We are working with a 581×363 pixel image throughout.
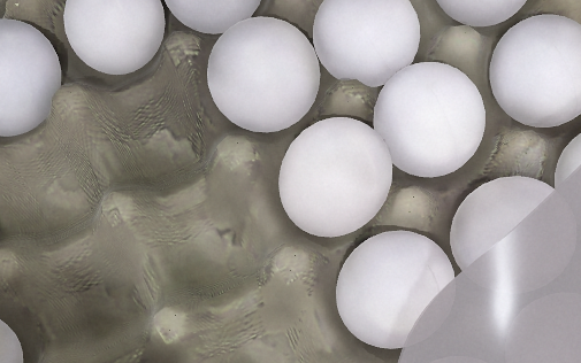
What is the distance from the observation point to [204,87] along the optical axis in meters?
0.377

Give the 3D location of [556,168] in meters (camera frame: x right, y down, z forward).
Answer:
(0.101, -0.005, 0.357)

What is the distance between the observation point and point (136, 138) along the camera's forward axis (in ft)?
1.288

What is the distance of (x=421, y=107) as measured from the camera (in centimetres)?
33.9

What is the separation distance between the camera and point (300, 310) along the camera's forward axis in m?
0.358

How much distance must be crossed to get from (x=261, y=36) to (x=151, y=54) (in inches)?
2.24

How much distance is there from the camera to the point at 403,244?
331 mm

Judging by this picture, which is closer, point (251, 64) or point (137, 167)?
point (251, 64)

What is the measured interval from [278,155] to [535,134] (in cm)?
9.9

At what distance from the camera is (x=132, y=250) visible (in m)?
0.364

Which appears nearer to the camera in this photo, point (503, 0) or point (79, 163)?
point (503, 0)

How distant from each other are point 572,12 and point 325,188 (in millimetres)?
123

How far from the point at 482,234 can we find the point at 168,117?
14.2 centimetres

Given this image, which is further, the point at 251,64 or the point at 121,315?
the point at 121,315

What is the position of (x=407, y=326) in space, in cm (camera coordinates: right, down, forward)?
(4.1, 5.1, 32.8)

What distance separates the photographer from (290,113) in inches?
13.99

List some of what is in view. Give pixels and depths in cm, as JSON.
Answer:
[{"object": "egg", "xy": [99, 21], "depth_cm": 35.7}]

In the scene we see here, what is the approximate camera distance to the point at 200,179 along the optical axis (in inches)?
14.60
